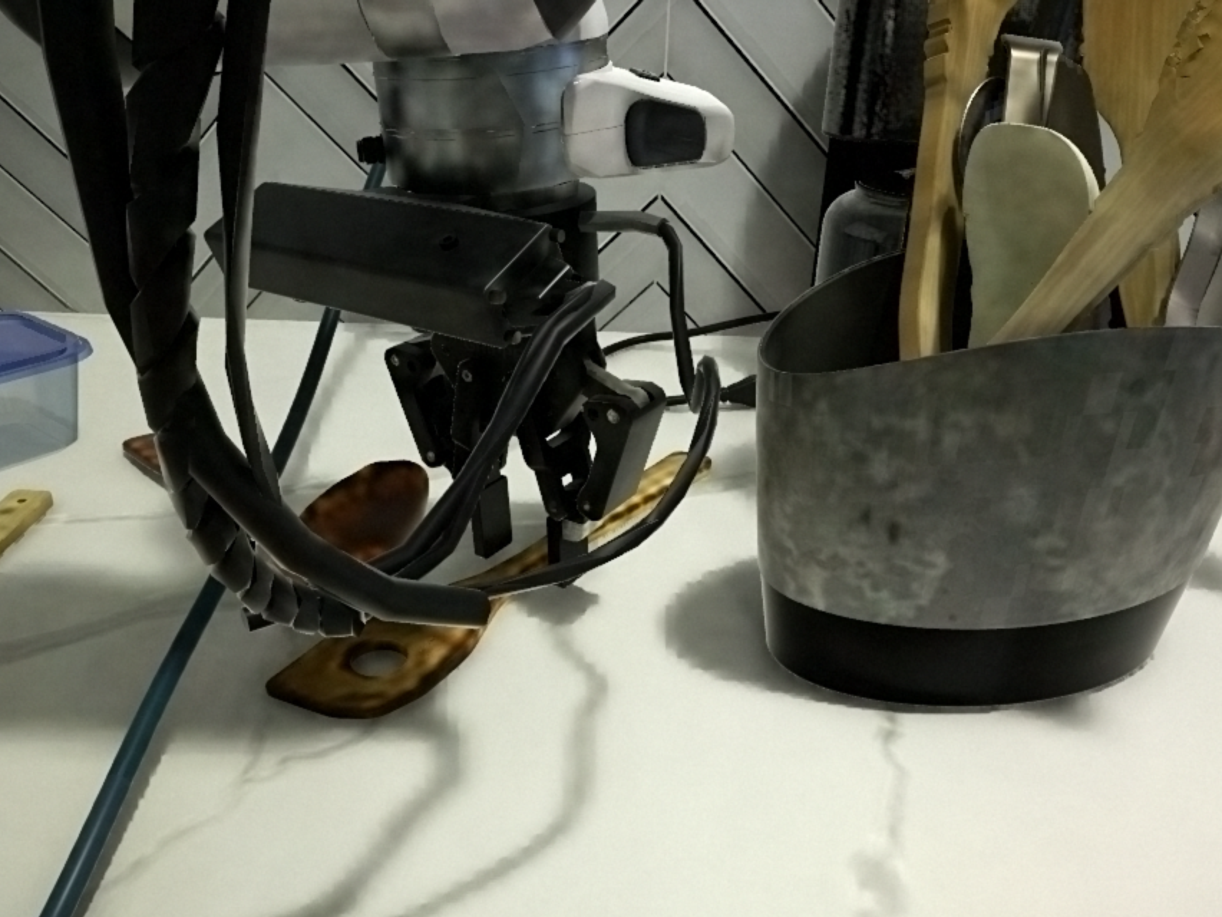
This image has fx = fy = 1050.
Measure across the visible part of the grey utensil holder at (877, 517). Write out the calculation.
Real size ≈ 18.7 cm
Edges: (756, 423), (1204, 554)
Size in pixels = √((1204 - 756)² + (554 - 423)²) = 467 px
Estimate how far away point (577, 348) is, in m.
0.42
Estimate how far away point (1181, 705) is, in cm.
42.6
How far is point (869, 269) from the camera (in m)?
0.43
